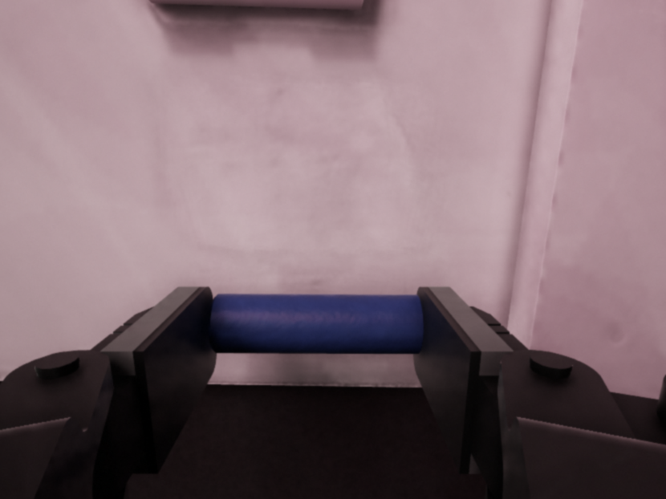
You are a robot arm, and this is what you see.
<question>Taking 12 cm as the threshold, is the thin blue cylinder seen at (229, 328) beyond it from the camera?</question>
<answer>no</answer>
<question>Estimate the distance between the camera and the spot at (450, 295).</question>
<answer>about 9 cm</answer>
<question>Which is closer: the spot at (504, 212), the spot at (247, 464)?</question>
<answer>the spot at (504, 212)</answer>
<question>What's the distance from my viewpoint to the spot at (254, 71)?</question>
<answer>about 11 cm</answer>
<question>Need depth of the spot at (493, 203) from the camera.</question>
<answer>about 12 cm</answer>
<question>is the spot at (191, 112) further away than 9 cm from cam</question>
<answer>yes</answer>
